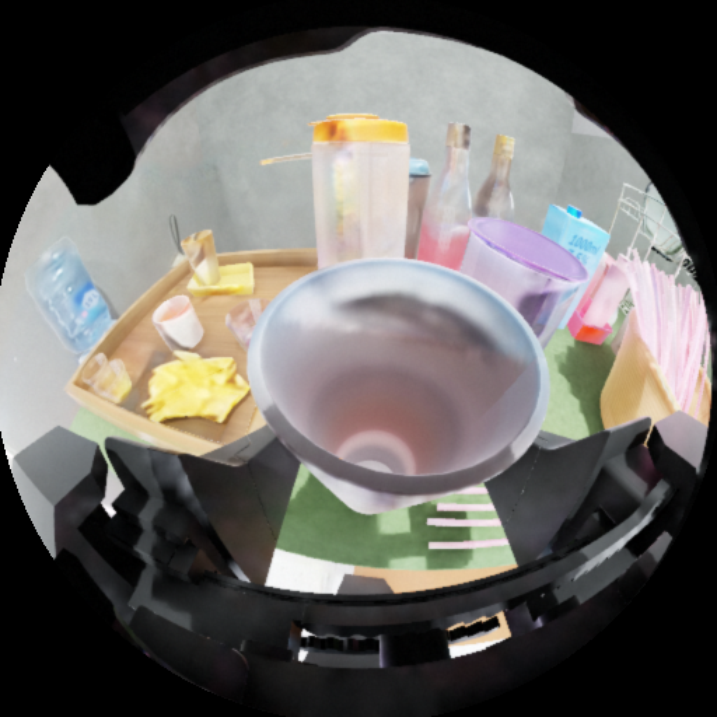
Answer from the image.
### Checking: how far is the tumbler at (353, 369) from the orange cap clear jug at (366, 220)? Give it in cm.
18.7

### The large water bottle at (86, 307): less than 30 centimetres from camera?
no

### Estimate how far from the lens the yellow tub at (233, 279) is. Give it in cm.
42.8

